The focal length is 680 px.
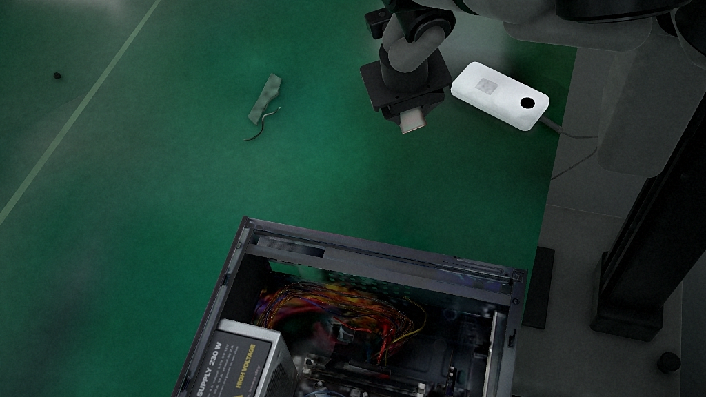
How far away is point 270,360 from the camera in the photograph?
0.738 m

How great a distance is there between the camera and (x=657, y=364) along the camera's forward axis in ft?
4.625

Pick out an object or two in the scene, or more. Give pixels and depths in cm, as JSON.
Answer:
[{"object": "grey-green flat strip", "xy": [271, 88], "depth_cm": 117.0}, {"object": "white power bank", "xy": [498, 89], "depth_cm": 110.4}]

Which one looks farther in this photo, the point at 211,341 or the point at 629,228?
the point at 629,228

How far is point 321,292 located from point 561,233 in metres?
0.872

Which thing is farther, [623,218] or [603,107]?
[623,218]

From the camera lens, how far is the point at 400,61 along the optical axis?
773 mm

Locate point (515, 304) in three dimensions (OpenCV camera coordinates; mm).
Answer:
(178, 117, 748)

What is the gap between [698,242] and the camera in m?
1.131

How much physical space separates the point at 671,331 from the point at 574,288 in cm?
21.3

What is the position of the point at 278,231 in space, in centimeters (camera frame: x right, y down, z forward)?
(-9.0, 4.0, 82.1)

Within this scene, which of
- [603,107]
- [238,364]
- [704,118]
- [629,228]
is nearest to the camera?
[238,364]

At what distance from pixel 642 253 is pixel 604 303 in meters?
0.232

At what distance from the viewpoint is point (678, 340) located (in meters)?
1.451

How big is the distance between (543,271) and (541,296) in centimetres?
6.2

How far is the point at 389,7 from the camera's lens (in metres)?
0.704

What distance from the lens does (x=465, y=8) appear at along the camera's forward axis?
555 mm

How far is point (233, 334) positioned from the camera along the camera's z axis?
0.756 meters
